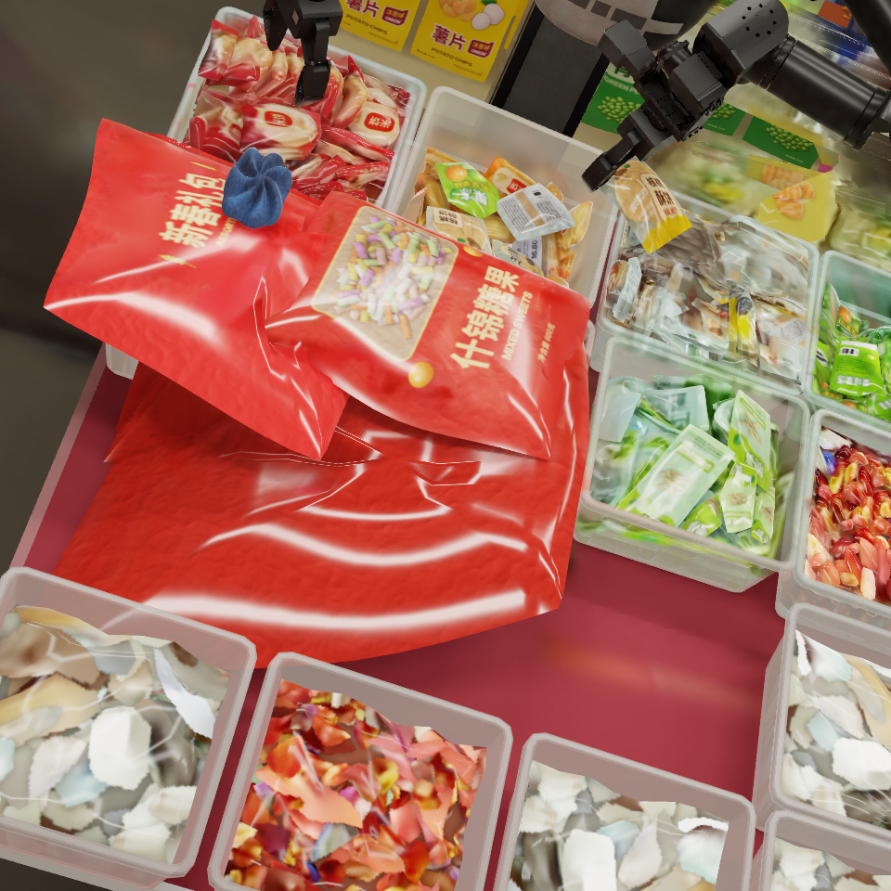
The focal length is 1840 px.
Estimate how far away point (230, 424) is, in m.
2.19
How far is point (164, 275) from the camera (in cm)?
212.4
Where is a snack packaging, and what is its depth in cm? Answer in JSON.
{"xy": [692, 331], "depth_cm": 247.4}
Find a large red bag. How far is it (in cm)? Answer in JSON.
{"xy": [160, 277], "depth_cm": 212.0}
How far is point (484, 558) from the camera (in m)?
2.16
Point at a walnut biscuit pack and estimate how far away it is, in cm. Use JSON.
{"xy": [643, 217], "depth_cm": 247.9}
